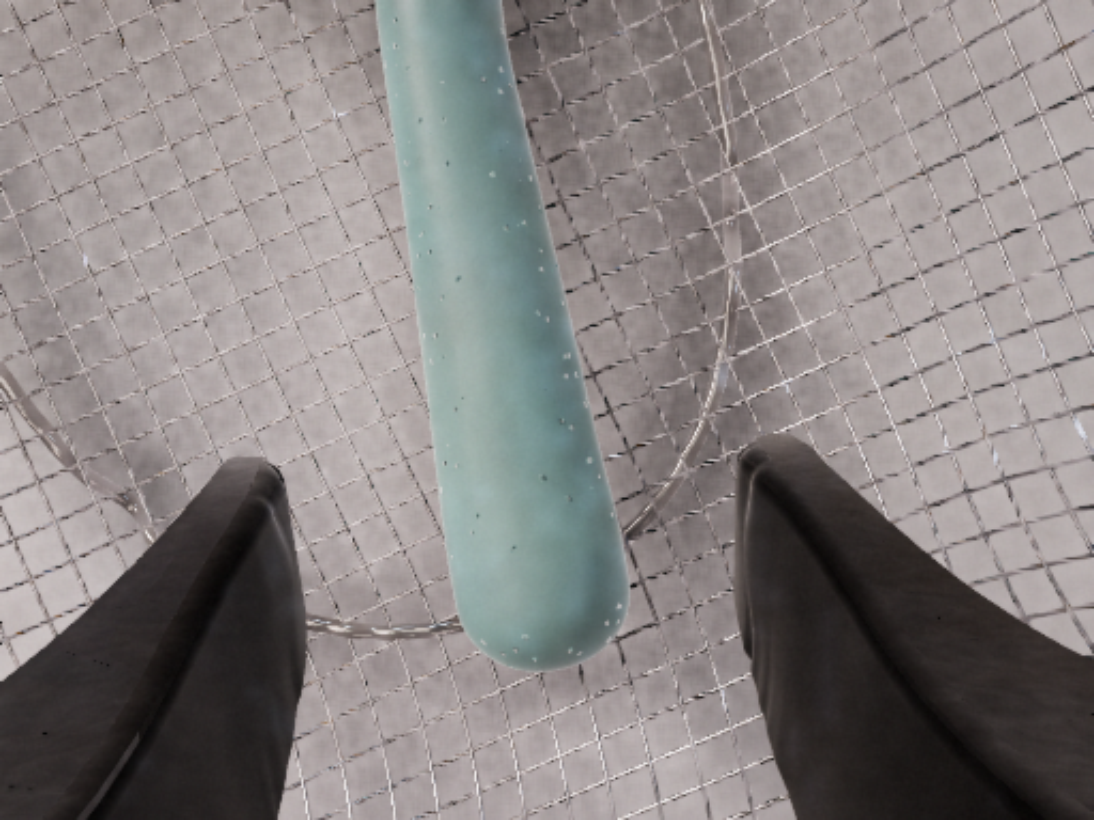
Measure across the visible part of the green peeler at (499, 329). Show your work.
True size ≈ 2.0 cm
Edge pixels: (421, 343), (570, 318)
Size in the image = √((570 − 421)² + (343 − 318)²) = 151 px
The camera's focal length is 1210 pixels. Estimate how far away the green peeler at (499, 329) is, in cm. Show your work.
Depth = focal length × true size ÷ size in the image = 1210 × 2.0 ÷ 151 = 16.0 cm
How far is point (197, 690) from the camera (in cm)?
9.0
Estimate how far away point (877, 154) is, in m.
0.19
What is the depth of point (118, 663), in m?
0.09
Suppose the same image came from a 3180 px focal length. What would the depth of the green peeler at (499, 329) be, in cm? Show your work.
Depth = focal length × true size ÷ size in the image = 3180 × 2.0 ÷ 151 = 42.1 cm
